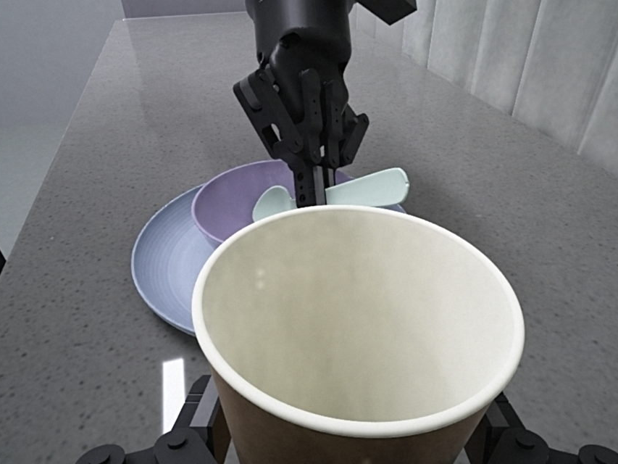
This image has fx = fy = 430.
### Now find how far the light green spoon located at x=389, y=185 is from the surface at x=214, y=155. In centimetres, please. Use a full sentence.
The distance separating the surface at x=214, y=155 and the light green spoon located at x=389, y=185 is roughly 32.8 cm.

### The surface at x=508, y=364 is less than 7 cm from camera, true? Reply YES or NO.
NO.

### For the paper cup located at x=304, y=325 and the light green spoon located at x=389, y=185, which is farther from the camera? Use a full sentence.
From the camera's viewpoint, the farther of the paper cup located at x=304, y=325 and the light green spoon located at x=389, y=185 is the light green spoon.

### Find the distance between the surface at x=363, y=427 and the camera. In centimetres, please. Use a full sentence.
Relative to the camera, the surface at x=363, y=427 sits at a depth of 8.4 cm.

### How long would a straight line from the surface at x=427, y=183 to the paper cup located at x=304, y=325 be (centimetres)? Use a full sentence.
The paper cup located at x=304, y=325 lies at a distance from the surface at x=427, y=183 of about 34.5 cm.

